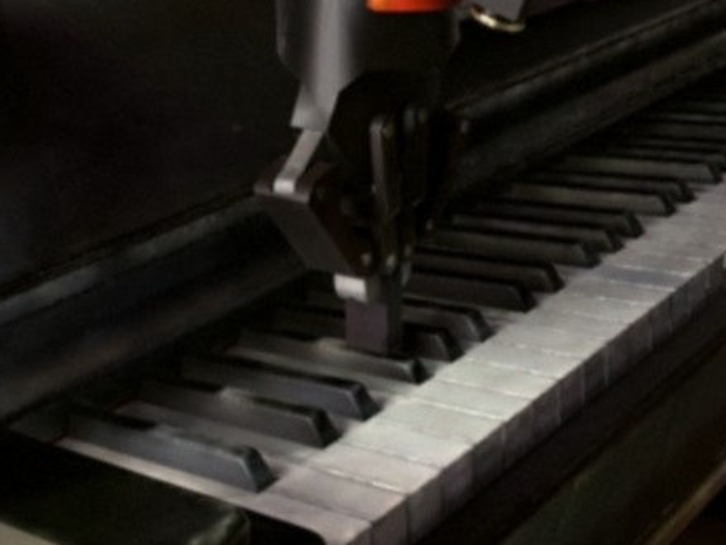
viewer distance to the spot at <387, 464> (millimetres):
536
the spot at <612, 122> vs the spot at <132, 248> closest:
spot at <132, 248>
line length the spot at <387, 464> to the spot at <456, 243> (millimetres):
258
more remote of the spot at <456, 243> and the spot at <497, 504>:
spot at <456, 243>
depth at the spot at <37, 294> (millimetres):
551
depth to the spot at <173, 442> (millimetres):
538
